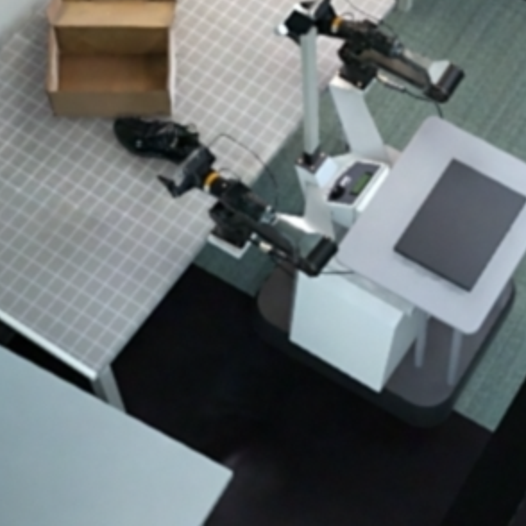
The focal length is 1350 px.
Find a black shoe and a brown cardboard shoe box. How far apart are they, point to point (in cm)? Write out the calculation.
Black shoe: at (169, 133), depth ≈ 354.3 cm
Brown cardboard shoe box: at (136, 52), depth ≈ 373.7 cm
Difference across the image ≈ 27.6 cm
Depth difference = 373.7 - 354.3 = 19.4 cm
Distance = √(difference across the image² + depth difference²) = √(27.6² + 19.4²) = 33.7 cm
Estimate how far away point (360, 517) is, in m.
4.000
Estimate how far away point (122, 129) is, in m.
3.588
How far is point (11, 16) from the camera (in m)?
3.728
